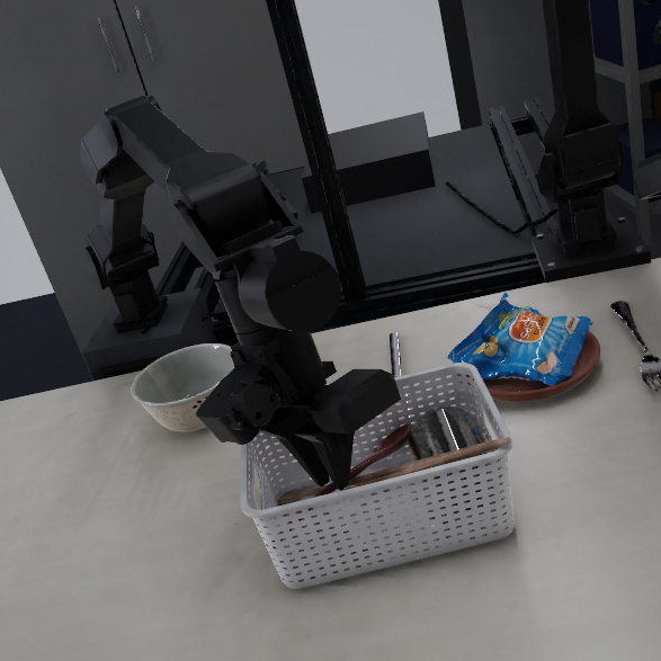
Input: Is the separation between the white basket at <337, 521> and the camera under 42 centimeters?
Output: no
Input: What's the distance from my viewpoint to the red wooden spoon at <399, 439>? Reply in plain English.
Output: In camera coordinates, the red wooden spoon at <399, 439> has a depth of 75.8 centimeters.
Input: Which is nearer to the camera, would you say: the point at <137, 291> or the blue chip bag at <523, 346>? Reply in plain English.
Output: Of the point at <137, 291> and the blue chip bag at <523, 346>, the camera is closer to the blue chip bag at <523, 346>.
Input: What's the camera depth reading for the brown plate at <519, 393>? Reply in plain English.
Output: The z-distance from the camera to the brown plate at <519, 393> is 83.4 centimeters.
Input: Camera distance of the silver fork at <650, 363>? Reply in plain English.
Output: The distance between the lens and the silver fork at <650, 363> is 85.2 centimeters.
